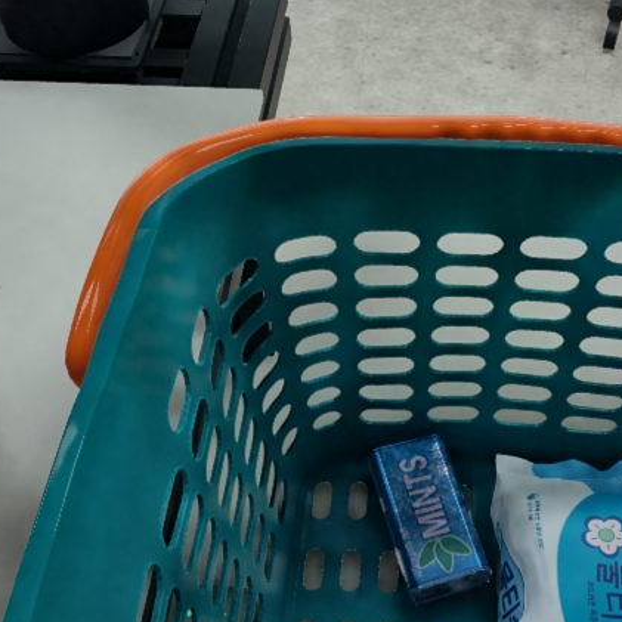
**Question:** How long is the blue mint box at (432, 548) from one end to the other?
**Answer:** Roughly 7.7cm

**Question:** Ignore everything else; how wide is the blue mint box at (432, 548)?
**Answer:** Roughly 3.9cm

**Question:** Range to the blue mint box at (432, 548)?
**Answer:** Roughly 39.6cm

